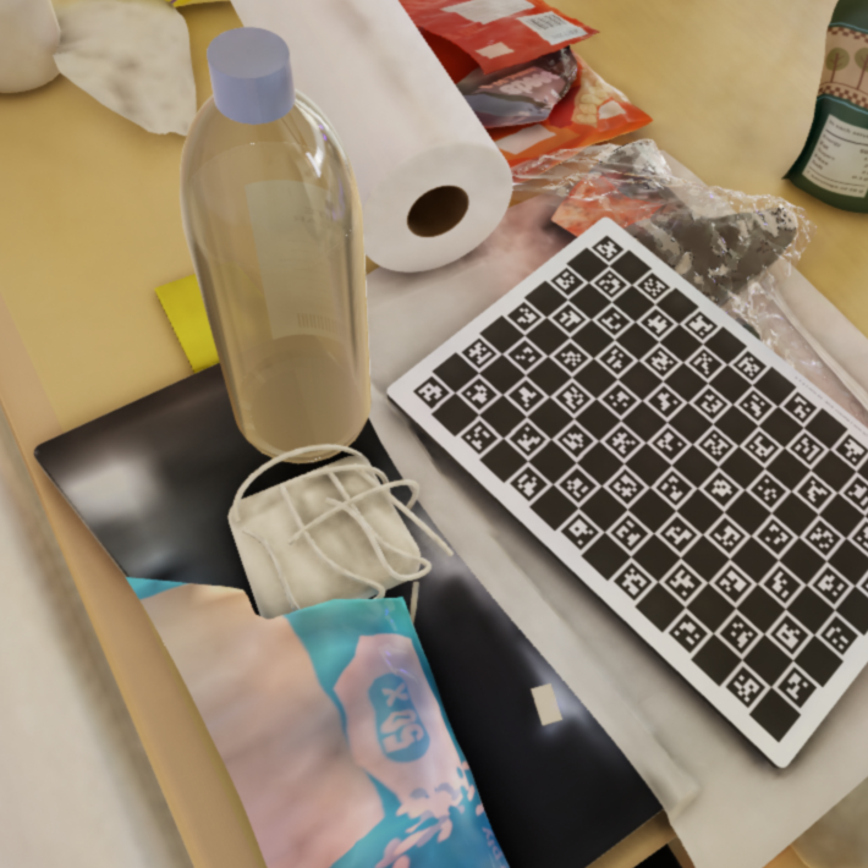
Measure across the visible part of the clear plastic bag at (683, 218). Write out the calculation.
Actual size ≈ 19.1 cm
Endpoints: (556, 150), (788, 275)
Apparent size = sqrt((788 - 556)^2 + (275 - 150)^2) = 264 px
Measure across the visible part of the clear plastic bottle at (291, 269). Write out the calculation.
Actual size ≈ 7.5 cm
Endpoints: (198, 281), (365, 261)
Apparent size = sqrt((365 - 198)^2 + (281 - 261)^2) = 168 px
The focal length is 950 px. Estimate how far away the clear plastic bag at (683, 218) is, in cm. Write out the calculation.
Distance from the camera = focal length * actual size / apparent size = 950 * 19.1 / 264 = 68.7 cm
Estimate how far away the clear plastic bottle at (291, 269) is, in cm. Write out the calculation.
Distance from the camera = focal length * actual size / apparent size = 950 * 7.5 / 168 = 42.4 cm
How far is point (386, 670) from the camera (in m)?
0.454
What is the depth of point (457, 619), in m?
0.506
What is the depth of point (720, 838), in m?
0.470
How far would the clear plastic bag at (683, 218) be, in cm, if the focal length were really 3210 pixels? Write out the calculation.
Distance from the camera = focal length * actual size / apparent size = 3210 * 19.1 / 264 = 232.2 cm
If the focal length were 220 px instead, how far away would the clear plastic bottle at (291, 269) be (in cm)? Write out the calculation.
Distance from the camera = focal length * actual size / apparent size = 220 * 7.5 / 168 = 9.8 cm
